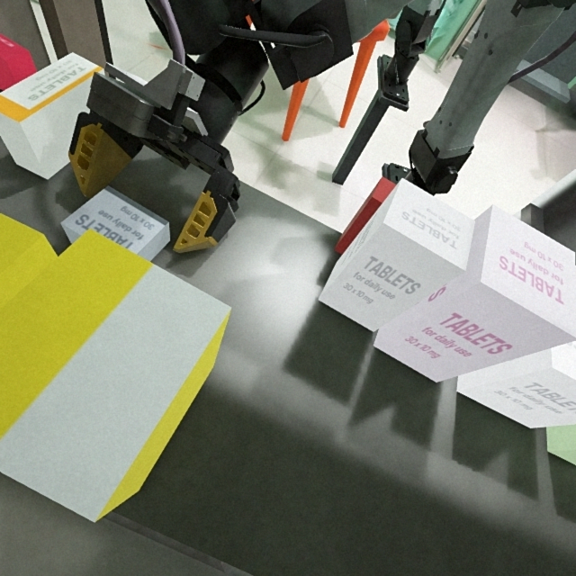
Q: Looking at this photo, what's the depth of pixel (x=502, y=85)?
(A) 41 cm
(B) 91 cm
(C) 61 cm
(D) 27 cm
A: (A)
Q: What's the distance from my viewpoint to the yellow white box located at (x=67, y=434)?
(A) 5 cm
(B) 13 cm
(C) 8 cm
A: (B)
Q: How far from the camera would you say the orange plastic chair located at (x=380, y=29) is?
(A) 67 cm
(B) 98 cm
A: (B)
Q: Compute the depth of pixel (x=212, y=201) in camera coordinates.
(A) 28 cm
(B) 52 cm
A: (A)
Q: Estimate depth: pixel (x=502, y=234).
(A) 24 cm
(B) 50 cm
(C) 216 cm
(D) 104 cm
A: (A)
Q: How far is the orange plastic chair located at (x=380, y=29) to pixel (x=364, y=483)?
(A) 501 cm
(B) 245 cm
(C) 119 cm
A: (C)
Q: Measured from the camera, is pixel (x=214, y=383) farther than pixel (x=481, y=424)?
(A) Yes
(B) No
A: (B)
